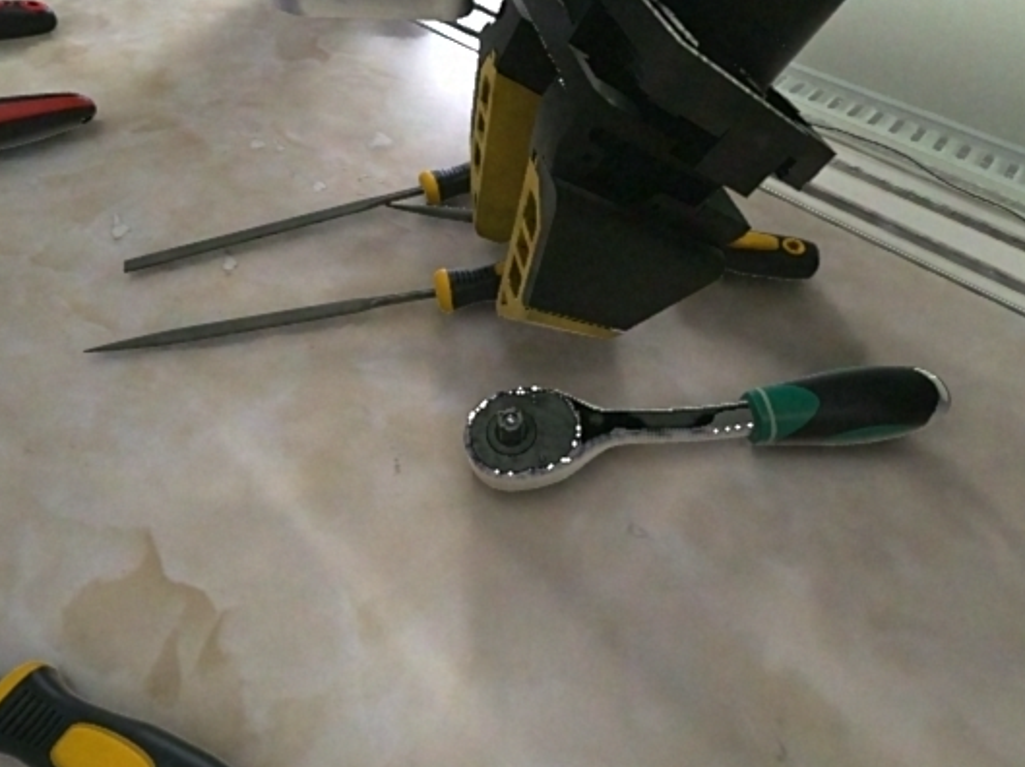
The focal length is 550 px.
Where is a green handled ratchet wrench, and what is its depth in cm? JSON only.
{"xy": [504, 442], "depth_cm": 15.2}
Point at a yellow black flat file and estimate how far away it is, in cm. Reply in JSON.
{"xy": [446, 179], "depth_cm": 23.1}
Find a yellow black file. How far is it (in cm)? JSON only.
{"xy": [477, 285], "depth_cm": 19.5}
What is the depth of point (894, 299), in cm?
21.6
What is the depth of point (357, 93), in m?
0.293
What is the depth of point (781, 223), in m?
0.241
